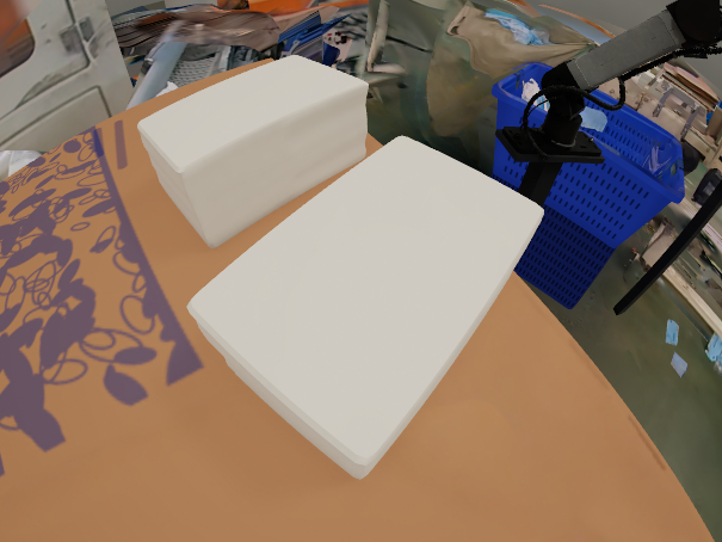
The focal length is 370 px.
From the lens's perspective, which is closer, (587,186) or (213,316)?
(213,316)

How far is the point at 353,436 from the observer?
97mm

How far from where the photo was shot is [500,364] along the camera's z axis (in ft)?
0.591

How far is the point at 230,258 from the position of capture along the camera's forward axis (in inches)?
8.57

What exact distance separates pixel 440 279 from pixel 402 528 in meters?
0.109

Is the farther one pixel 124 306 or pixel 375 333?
pixel 124 306

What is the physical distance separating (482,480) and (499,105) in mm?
1181

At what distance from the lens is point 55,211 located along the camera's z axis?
248 millimetres

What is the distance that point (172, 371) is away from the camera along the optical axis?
6.79 inches

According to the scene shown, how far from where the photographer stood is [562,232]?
1218mm

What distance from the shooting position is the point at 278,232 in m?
0.142

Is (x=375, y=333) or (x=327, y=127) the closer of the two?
(x=375, y=333)

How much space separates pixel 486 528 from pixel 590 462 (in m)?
0.066

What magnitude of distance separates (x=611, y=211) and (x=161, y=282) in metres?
1.259

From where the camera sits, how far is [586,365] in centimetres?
17.9

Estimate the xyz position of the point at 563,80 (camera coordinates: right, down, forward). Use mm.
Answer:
(316, -301, 462)

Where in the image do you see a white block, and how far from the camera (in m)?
(387, 253), 0.137 m

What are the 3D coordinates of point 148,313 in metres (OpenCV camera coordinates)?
(-0.127, 0.024, 0.193)
